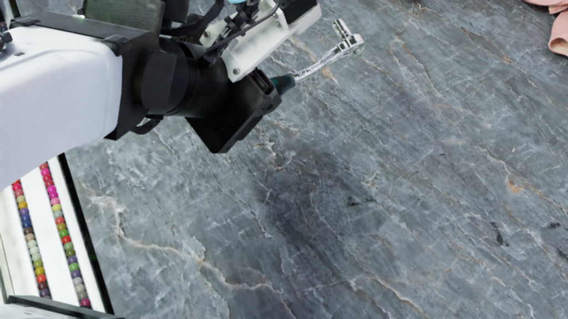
> is the camera less than 490 millimetres away from point 48,288
(A) Yes
(B) No
(B)
> is the camera less than 400 millimetres away from point 349,164
(A) No
(B) Yes
(A)
> is the camera less than 500 millimetres away from point 18,119
(A) No
(B) Yes
(B)
> is the camera less than 1000 millimetres away from point 183,108
(A) Yes
(B) No
(A)
> is the camera less than 300 millimetres away from point 170,8
(A) No
(B) Yes
(A)
> is the camera less than 300 millimetres away from point 224,121
(A) Yes
(B) No
(B)
